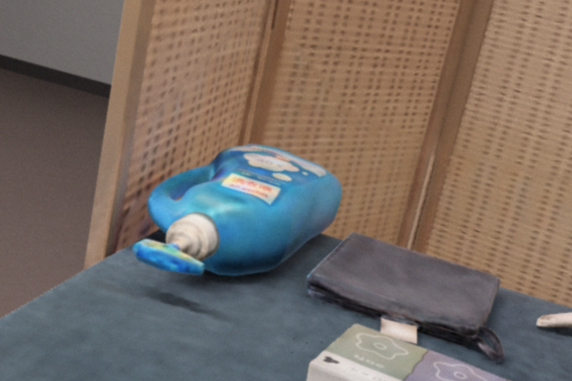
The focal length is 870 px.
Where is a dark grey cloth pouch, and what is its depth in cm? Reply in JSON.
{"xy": [401, 296], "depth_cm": 72.9}
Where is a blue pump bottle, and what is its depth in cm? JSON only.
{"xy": [272, 188], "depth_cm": 75.3}
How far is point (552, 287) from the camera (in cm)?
156.0
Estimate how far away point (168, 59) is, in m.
0.80
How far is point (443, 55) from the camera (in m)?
1.55
